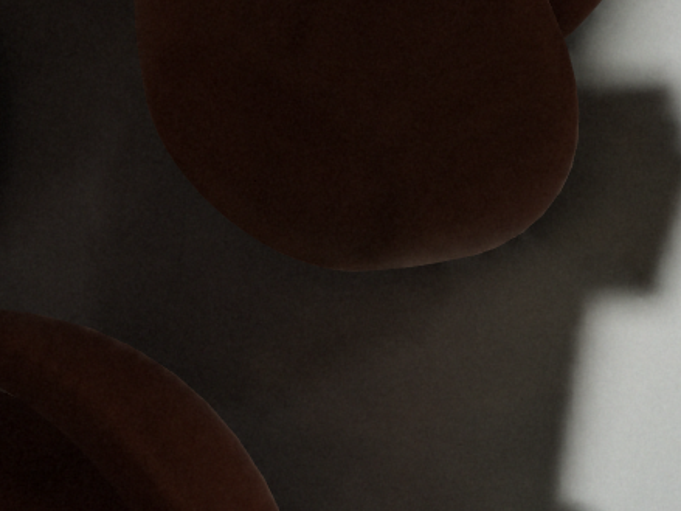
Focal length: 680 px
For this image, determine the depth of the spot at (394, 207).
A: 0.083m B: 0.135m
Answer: A: 0.083m
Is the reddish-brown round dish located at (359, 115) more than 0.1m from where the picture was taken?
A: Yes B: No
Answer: B: No
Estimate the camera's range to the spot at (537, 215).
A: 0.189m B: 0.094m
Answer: B: 0.094m
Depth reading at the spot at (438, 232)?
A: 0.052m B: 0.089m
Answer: B: 0.089m
